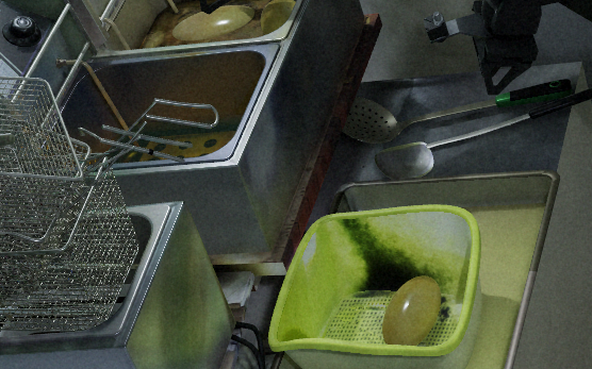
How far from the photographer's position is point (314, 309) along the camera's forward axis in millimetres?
2646

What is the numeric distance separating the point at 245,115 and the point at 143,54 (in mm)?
292

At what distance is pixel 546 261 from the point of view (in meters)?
2.71

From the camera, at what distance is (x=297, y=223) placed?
268.7 centimetres

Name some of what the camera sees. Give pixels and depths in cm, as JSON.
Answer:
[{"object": "steel double deep fryer", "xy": [312, 51], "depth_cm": 282.6}]

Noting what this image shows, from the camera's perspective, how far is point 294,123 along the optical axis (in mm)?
2744

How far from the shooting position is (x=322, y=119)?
2.85 meters

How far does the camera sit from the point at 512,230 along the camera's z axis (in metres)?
2.71

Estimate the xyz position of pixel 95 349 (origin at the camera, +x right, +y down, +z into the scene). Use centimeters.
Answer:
(-24.0, 19.7, 225.2)

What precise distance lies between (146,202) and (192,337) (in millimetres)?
287

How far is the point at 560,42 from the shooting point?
355.8 centimetres

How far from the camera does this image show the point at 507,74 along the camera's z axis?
2442mm

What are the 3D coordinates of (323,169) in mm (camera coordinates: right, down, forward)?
(40, -22, 2793)
